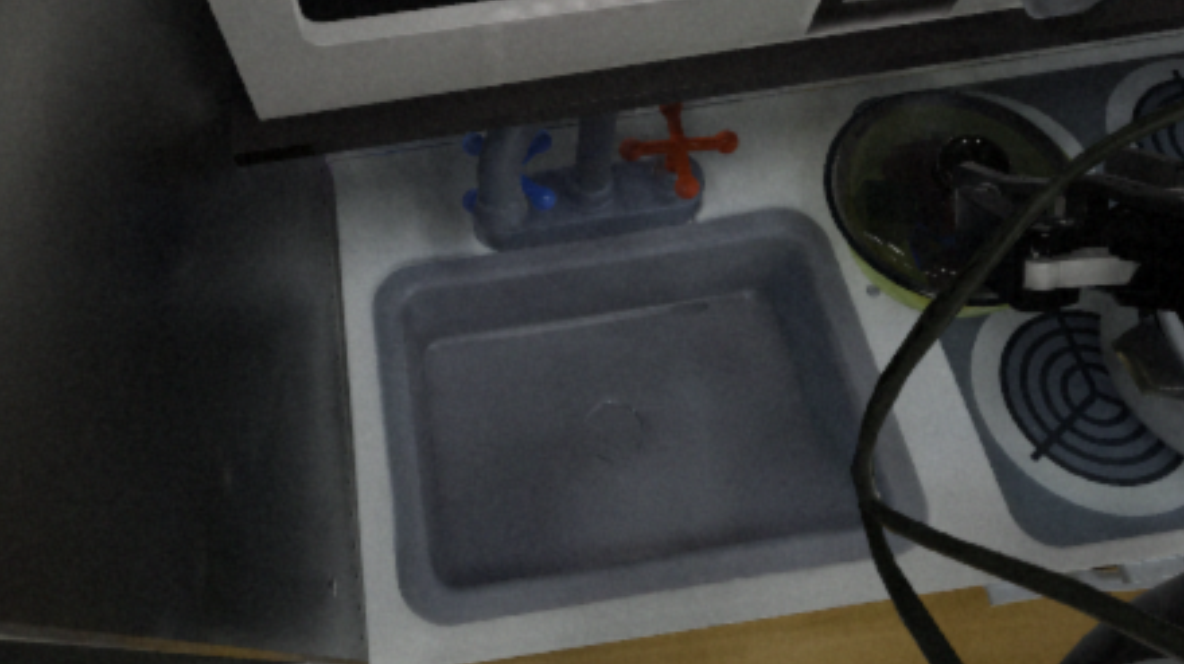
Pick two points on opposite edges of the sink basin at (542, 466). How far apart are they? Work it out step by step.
Physical size: about 18.3 cm
Edge pixels: (600, 236), (656, 590)
Size in the image = sqrt((656 - 600)^2 + (590 - 236)^2) = 358 px
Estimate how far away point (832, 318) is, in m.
0.470
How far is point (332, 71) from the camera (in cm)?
28.2
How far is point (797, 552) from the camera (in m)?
0.417
